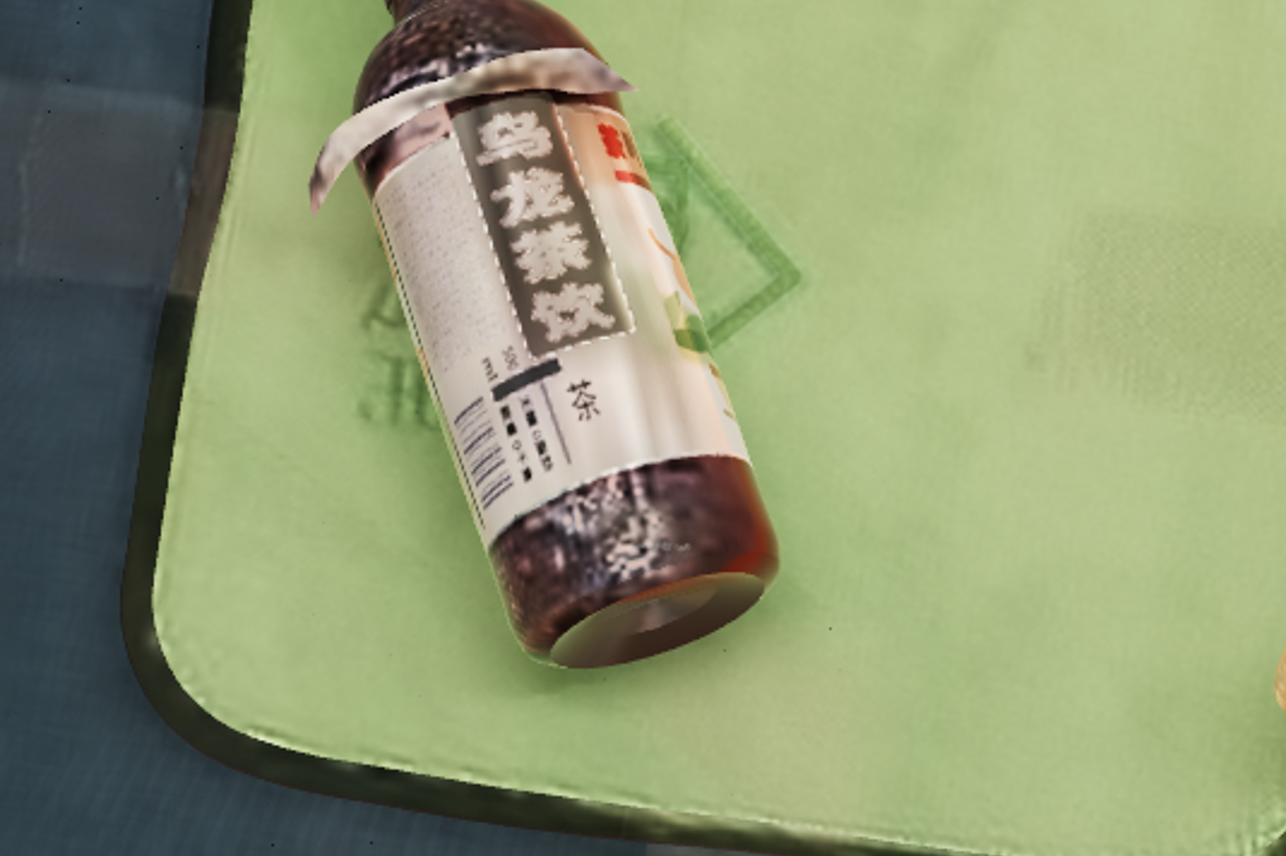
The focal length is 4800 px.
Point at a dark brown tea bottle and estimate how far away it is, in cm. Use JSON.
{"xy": [604, 417], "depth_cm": 110.9}
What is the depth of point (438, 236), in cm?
113.3
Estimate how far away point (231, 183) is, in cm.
120.0
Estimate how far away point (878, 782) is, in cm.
114.2
